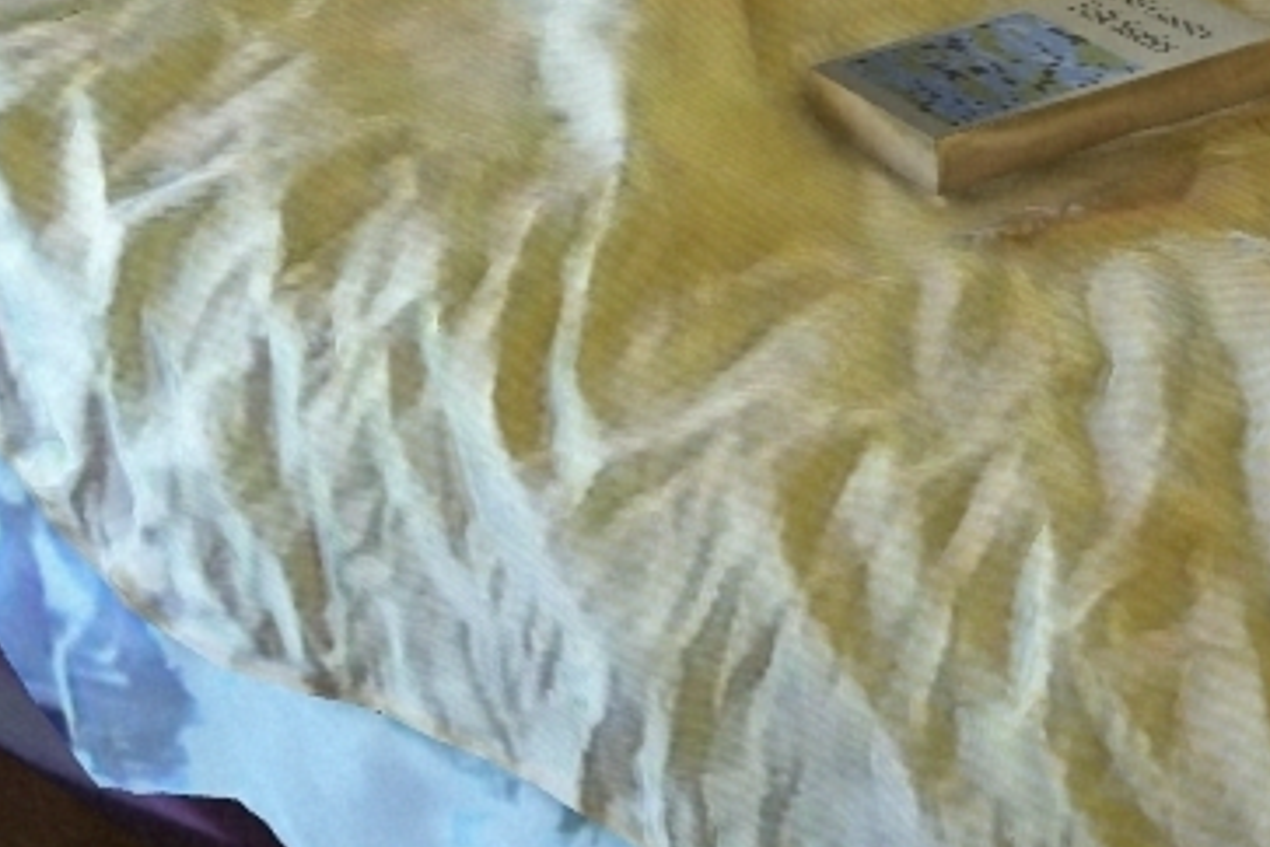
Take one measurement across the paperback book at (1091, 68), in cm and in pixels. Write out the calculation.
Physical span ~ 21.3 cm
Endpoints: (843, 139), (1258, 21)
Span in pixels = sqrt((1258 - 843)**2 + (139 - 21)**2) = 431 px
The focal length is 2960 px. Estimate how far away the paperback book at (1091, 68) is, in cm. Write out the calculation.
Depth = focal length * physical span / span in pixels = 2960 * 21.3 / 431 = 146.3 cm
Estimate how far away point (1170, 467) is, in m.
1.164
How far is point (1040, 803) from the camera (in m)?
1.134
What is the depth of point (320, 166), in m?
1.375
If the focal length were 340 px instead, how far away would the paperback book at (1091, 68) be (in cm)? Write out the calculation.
Depth = focal length * physical span / span in pixels = 340 * 21.3 / 431 = 16.8 cm
